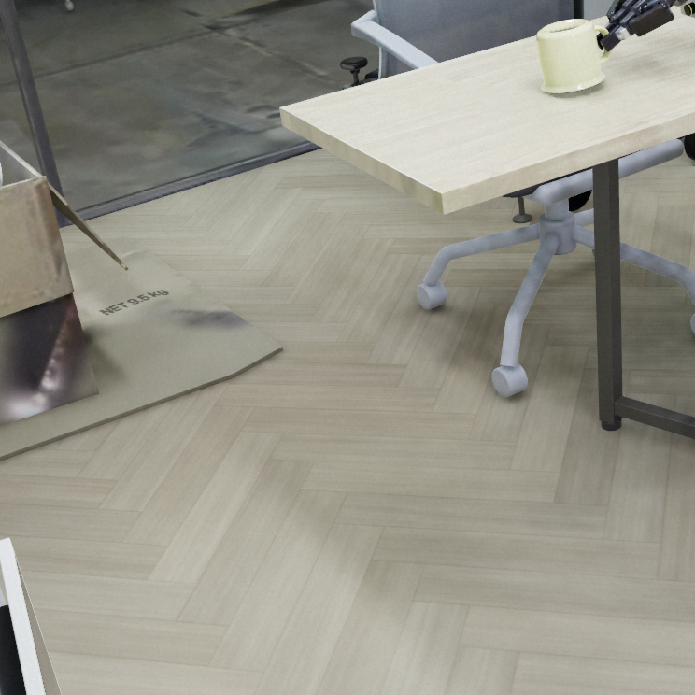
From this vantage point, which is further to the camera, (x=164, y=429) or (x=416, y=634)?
(x=164, y=429)

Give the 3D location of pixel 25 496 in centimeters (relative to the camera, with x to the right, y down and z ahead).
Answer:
(-61.0, 28.2, 236.7)

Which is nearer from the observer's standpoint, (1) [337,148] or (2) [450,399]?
(1) [337,148]

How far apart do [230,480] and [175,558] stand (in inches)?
9.13

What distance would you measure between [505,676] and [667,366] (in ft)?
2.979

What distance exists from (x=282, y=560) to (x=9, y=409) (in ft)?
2.665

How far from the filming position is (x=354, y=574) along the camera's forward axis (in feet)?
6.656

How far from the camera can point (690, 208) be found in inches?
122.79

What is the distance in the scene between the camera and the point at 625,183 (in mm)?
3320

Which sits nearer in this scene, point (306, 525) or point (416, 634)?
point (416, 634)

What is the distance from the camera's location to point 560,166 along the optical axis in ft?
5.356

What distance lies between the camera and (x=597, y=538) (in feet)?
6.641

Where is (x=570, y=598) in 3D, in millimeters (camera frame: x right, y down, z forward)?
(340, 383, 1906)

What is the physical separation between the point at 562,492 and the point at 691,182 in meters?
1.412

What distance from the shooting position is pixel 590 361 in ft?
8.277

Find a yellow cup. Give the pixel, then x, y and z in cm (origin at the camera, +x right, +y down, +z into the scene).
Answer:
(564, 48), at (31.3, -43.2, 180.2)

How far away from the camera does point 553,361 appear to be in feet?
8.344

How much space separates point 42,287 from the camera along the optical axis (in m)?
2.505
